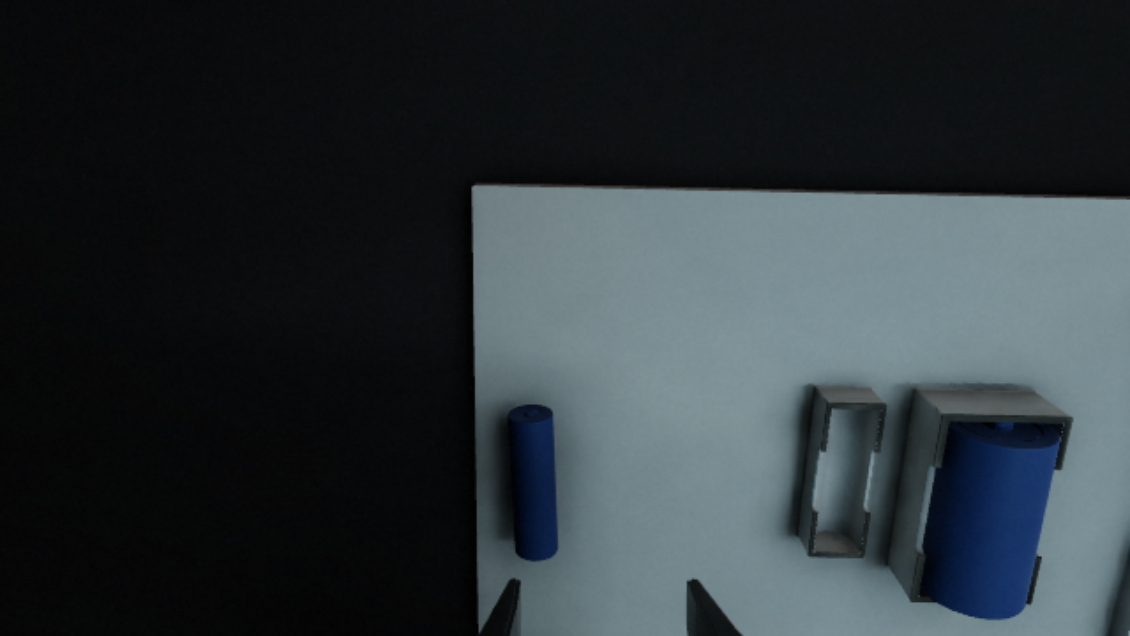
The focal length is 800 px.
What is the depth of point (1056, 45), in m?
0.231
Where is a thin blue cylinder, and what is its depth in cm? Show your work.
Pixel: (539, 454)
Endpoints: (529, 404), (538, 561)
Span in pixels = √((538 − 529)² + (561 − 404)²) = 157 px
Physical span ≈ 5.2 cm
Distance = focal length × physical span ÷ span in pixels = 800 × 5.2 ÷ 157 = 26.5 cm
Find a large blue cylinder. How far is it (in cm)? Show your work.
Pixel: (979, 539)
Endpoints: (964, 614), (1004, 422)
Span in pixels = √((1004 − 964)² + (614 − 422)²) = 196 px
Physical span ≈ 6.1 cm
Distance = focal length × physical span ÷ span in pixels = 800 × 6.1 ÷ 196 = 24.9 cm
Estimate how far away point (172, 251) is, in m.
0.251
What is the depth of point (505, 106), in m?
0.238
